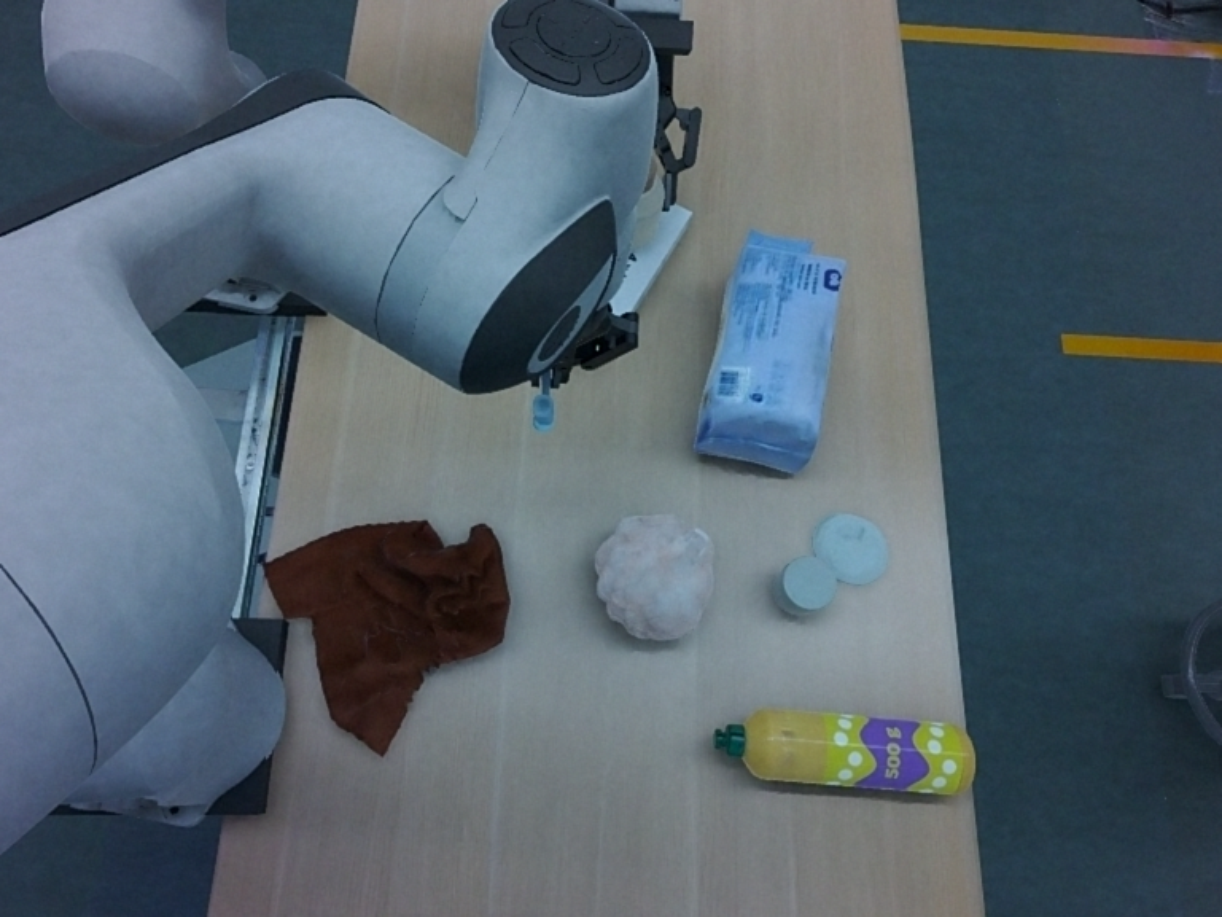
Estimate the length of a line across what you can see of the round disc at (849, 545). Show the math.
Real size ~ 8.3 cm
Edges: (822, 518), (880, 576)
Size in pixels = sqrt((880 - 822)**2 + (576 - 518)**2) = 82 px
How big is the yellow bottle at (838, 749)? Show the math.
Real size ~ 20.8 cm
Edges: (744, 741), (975, 761)
Size in pixels = sqrt((975 - 744)**2 + (761 - 741)**2) = 232 px
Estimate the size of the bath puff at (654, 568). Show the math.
Real size ~ 11.9 cm
Edges: (654, 514), (654, 639)
Size in pixels = 639 - 514 = 125 px
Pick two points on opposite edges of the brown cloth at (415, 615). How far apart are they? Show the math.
Real size ~ 19.6 cm
Edges: (316, 663), (505, 573)
Size in pixels = sqrt((505 - 316)**2 + (663 - 573)**2) = 209 px
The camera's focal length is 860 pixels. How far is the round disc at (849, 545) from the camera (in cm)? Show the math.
Depth = focal length * real size / size in pixels = 860 * 8.3 / 82 = 87.0 cm
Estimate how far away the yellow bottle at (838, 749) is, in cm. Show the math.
Depth = focal length * real size / size in pixels = 860 * 20.8 / 232 = 77.1 cm
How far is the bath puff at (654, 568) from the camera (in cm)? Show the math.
Depth = focal length * real size / size in pixels = 860 * 11.9 / 125 = 81.9 cm
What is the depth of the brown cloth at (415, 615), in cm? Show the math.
Depth = focal length * real size / size in pixels = 860 * 19.6 / 209 = 80.7 cm
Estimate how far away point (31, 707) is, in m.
0.175
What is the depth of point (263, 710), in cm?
75.3
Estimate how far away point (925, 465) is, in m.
0.938
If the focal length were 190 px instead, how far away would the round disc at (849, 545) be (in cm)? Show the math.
Depth = focal length * real size / size in pixels = 190 * 8.3 / 82 = 19.2 cm
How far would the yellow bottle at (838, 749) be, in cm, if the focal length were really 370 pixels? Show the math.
Depth = focal length * real size / size in pixels = 370 * 20.8 / 232 = 33.2 cm
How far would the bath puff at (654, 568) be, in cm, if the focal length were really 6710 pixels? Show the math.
Depth = focal length * real size / size in pixels = 6710 * 11.9 / 125 = 638.8 cm
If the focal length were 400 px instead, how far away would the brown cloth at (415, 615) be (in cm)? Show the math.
Depth = focal length * real size / size in pixels = 400 * 19.6 / 209 = 37.5 cm
